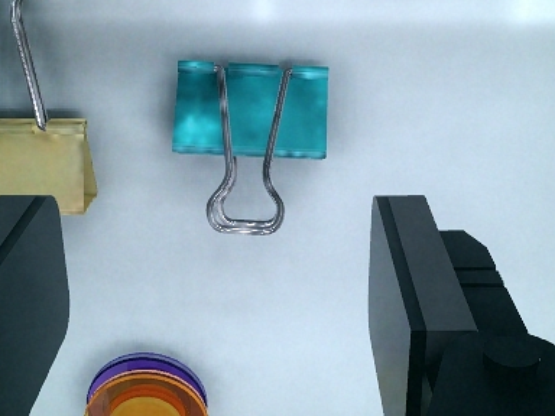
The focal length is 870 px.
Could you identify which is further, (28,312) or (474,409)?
(28,312)

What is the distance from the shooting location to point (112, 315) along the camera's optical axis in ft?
0.70

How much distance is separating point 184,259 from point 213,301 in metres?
0.01

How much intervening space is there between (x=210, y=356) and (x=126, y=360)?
0.02 m

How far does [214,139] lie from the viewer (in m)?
0.18

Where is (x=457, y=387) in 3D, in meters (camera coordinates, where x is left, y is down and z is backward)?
(-0.016, 0.016, -0.075)

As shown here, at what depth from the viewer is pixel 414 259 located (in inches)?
3.89

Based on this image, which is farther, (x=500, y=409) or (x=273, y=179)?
(x=273, y=179)

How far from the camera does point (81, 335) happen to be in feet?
0.71

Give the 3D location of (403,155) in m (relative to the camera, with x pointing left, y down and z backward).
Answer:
(-0.028, -0.012, -0.195)

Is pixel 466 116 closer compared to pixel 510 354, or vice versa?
pixel 510 354

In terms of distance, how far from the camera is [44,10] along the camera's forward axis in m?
0.18

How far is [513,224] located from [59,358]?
11.6cm

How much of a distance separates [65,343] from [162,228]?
41 millimetres

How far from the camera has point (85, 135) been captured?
0.620ft

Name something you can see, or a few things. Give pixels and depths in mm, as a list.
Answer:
- yellow binder clip (25, 162): 187 mm
- teal binder clip (259, 93): 182 mm

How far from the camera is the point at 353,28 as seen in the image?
183 mm

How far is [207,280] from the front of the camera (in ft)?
0.69
